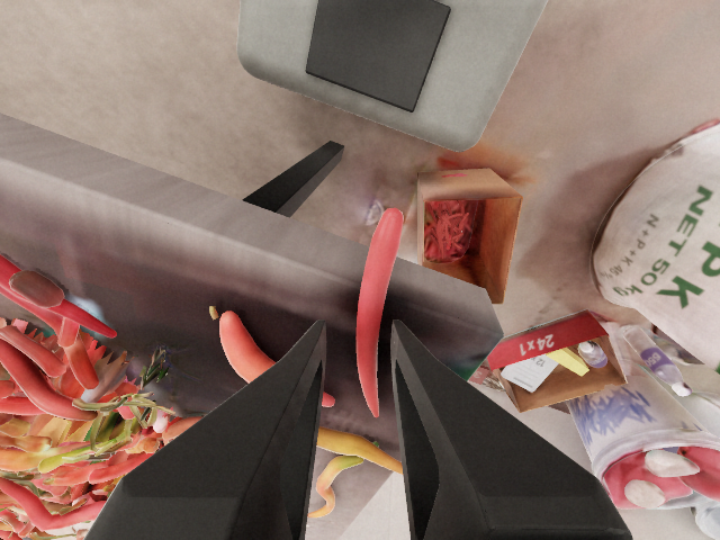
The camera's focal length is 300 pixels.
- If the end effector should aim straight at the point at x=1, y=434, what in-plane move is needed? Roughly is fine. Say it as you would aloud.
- Seven inches left / three inches down.
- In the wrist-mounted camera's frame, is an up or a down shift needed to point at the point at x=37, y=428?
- Down.
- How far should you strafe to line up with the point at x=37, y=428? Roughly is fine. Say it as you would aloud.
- Seven inches left.
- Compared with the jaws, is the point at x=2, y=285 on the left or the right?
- Left.
